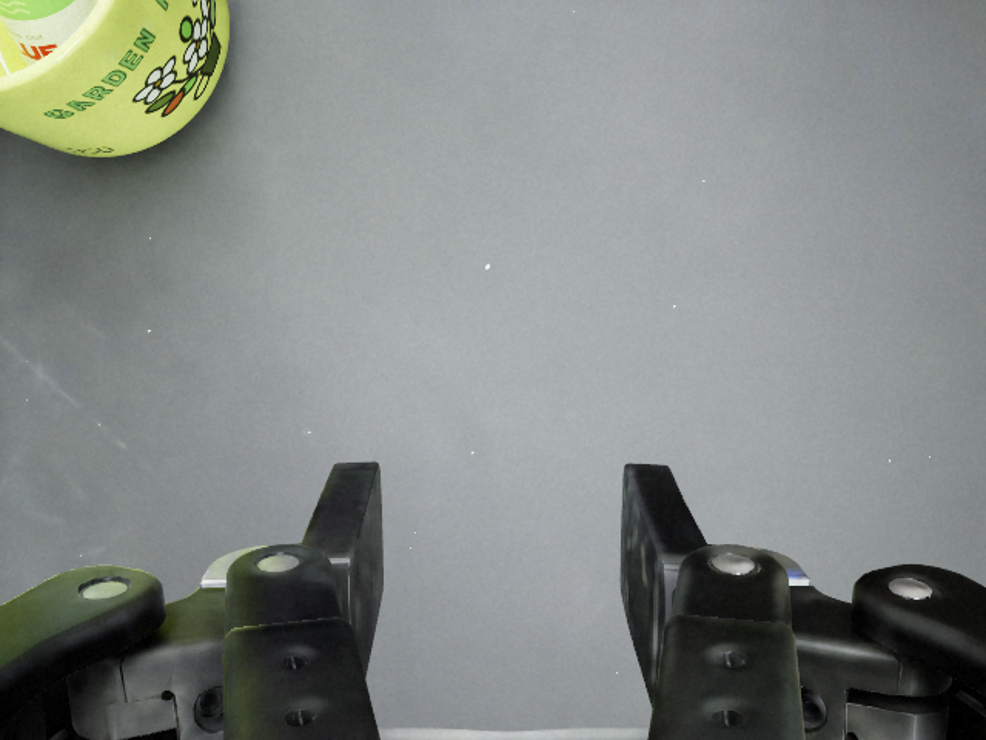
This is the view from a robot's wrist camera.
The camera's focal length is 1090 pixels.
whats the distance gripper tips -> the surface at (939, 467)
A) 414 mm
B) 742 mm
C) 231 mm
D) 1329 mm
C) 231 mm
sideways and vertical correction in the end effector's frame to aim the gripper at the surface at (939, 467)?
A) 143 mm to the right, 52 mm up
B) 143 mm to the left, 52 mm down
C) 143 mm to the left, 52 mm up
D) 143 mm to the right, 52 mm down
D) 143 mm to the right, 52 mm down
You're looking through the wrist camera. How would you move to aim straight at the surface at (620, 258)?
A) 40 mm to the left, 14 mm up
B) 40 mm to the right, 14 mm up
B) 40 mm to the right, 14 mm up
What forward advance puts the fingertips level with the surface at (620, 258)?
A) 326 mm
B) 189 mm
B) 189 mm
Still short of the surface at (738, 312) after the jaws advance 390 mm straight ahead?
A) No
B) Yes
A) No
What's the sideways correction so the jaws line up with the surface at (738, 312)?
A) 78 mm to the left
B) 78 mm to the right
B) 78 mm to the right
